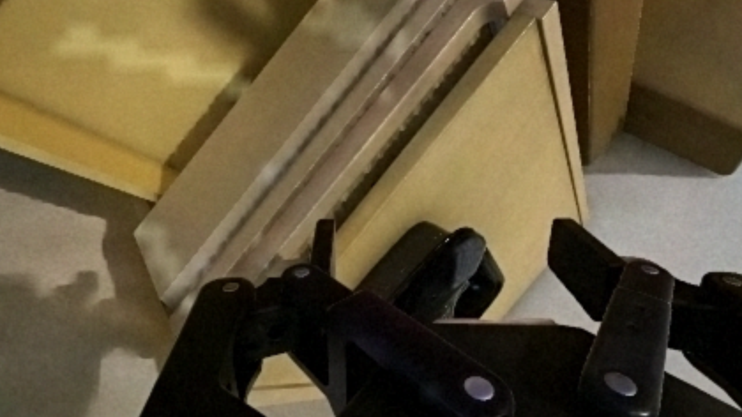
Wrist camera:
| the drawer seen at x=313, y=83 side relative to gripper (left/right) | left |
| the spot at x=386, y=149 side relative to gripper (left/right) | left |
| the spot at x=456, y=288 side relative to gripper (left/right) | right |
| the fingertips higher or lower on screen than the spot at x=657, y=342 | higher |
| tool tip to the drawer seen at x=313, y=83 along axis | 0.210 metres |
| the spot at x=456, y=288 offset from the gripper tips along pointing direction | 0.105 metres |
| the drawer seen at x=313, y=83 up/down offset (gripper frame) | 0.043 metres up |
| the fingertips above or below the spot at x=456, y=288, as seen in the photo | above |
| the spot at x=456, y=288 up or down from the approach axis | down |
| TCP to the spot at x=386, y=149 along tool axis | 0.162 metres |
